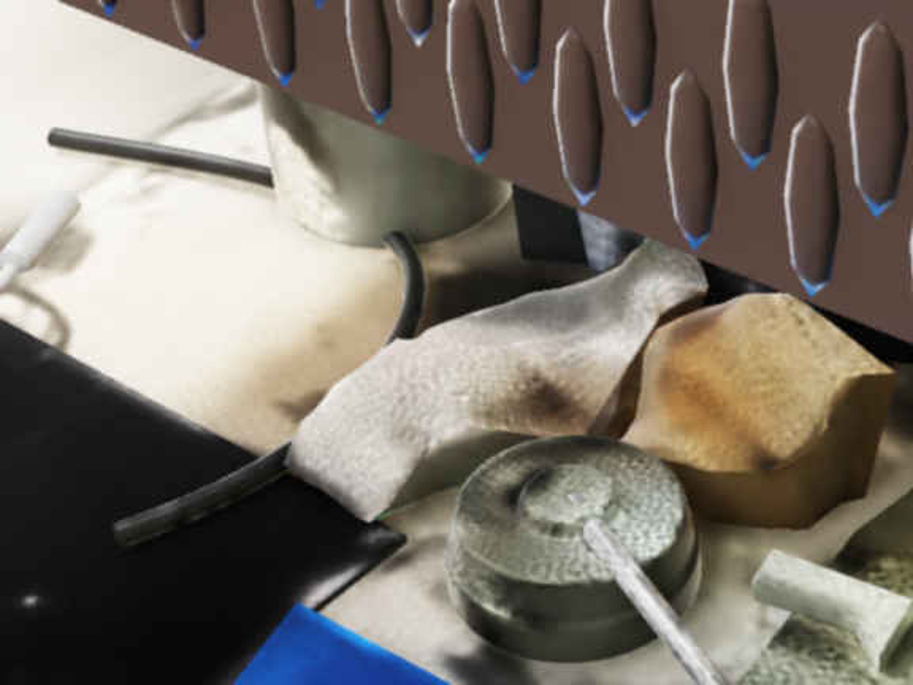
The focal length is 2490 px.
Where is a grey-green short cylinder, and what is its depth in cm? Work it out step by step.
Pixel: (560, 584)
Opposite edges: (448, 531), (700, 568)
Apparent size = sqrt((700 - 448)**2 + (568 - 531)**2) = 255 px
Real size ~ 7.8 cm
Depth = focal length * real size / apparent size = 2490 * 7.8 / 255 = 76.2 cm
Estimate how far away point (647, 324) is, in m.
0.832
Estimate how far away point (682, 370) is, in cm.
81.4
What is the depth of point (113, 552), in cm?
79.6
